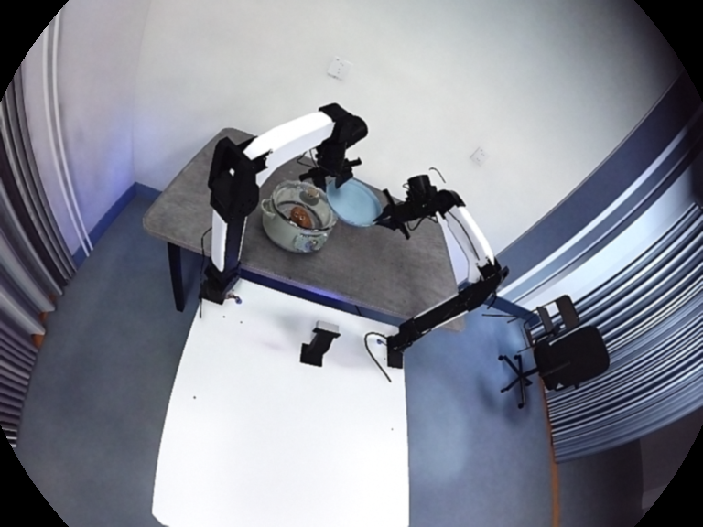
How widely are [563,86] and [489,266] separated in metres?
1.201

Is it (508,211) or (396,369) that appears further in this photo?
(508,211)

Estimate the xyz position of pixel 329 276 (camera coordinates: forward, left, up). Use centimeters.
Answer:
(93.3, 7.6, -4.7)

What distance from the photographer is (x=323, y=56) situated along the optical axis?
2.961ft

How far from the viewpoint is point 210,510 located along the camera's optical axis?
0.344 m

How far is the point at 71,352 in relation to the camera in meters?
0.766

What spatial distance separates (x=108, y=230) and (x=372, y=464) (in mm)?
1910

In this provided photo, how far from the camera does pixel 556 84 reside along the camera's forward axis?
0.835 metres

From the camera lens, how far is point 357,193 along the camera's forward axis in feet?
2.882

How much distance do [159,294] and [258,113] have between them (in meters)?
1.113

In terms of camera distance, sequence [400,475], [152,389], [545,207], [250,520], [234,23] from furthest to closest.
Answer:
[545,207]
[152,389]
[234,23]
[400,475]
[250,520]

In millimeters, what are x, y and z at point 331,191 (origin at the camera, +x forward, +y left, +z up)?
(822, 62, 228)

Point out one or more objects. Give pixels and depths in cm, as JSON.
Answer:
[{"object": "grey green cooking pot", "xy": [272, 227], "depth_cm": 83.4}]

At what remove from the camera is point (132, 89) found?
2.835 ft

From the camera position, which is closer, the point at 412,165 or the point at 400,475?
the point at 400,475

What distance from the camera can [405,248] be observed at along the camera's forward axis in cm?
125.7

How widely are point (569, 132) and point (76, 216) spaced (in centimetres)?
274.5

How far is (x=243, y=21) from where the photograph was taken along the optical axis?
2.433 ft
